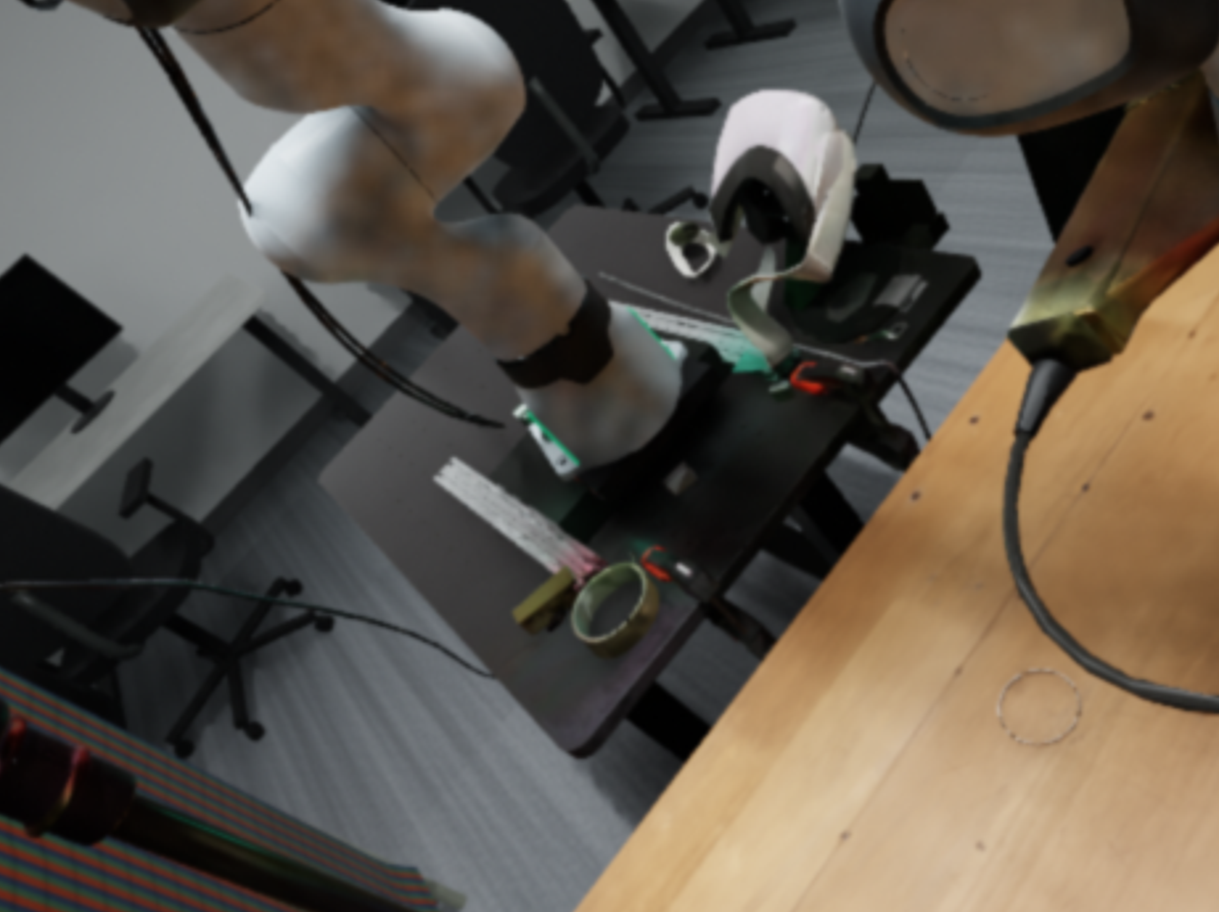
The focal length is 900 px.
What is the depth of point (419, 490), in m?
1.220
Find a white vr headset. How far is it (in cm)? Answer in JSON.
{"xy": [815, 199], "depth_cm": 83.8}
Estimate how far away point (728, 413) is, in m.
0.944
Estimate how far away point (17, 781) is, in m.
0.382
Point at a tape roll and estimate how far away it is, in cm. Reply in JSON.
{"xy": [638, 630], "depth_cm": 79.9}
